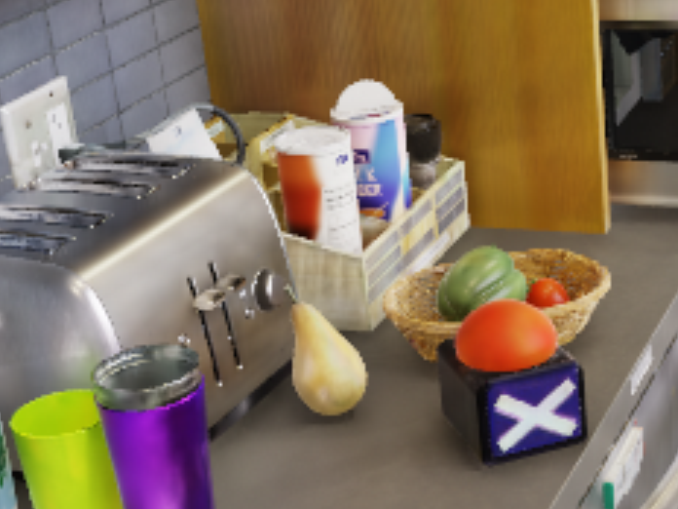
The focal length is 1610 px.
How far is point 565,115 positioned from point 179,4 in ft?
1.542

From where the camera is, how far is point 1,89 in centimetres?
159.6

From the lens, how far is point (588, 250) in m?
1.771

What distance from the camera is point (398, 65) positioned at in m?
1.839

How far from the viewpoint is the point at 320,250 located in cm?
161.4

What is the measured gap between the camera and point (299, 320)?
144.9 cm

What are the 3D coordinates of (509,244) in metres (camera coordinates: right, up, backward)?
(0.193, 0.012, -1.814)

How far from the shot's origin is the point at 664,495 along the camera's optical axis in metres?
1.419

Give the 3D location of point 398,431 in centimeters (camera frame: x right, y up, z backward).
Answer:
(5.3, -15.6, -142.6)

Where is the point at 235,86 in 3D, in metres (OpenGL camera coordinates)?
(-0.124, 0.202, -1.942)

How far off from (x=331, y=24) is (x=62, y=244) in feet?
1.979

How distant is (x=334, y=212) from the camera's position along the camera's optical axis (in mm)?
1628

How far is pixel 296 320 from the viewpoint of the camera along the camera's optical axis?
4.758 feet

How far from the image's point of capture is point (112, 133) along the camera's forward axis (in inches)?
69.90
